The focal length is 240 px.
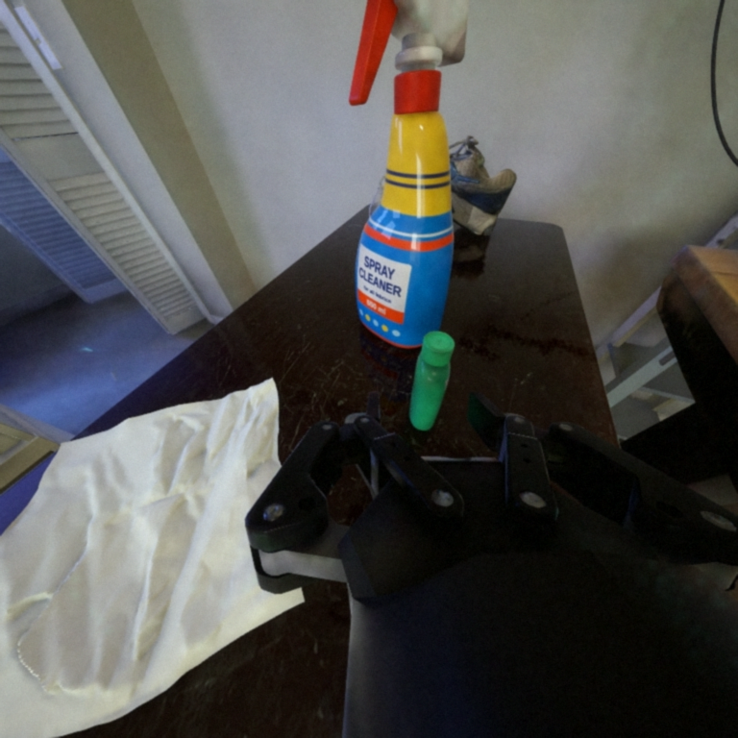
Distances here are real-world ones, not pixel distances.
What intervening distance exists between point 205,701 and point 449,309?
1.319ft

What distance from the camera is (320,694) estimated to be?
0.424 feet

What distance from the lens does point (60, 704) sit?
0.128m

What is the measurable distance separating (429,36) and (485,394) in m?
0.265

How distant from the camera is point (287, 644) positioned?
0.463ft

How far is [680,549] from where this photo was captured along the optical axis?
65 millimetres

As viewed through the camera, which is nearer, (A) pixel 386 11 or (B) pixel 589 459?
(B) pixel 589 459

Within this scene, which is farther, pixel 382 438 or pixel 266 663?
pixel 266 663

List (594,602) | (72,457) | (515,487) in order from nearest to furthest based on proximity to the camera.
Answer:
(594,602)
(515,487)
(72,457)

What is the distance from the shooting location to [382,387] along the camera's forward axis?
0.852 feet

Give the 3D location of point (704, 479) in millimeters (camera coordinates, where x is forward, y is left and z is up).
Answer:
(271, -385, -127)

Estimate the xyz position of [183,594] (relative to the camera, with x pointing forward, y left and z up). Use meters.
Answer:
(0.152, 0.120, -0.146)

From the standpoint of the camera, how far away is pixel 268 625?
0.146 meters

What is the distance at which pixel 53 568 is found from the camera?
163 mm

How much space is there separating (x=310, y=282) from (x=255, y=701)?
0.431 m

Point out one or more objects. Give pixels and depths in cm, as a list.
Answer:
- spray bottle (418, 236): 19.9 cm
- small green bottle (431, 378): 17.1 cm

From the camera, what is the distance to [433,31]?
14.0cm

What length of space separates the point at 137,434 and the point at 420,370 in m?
0.269
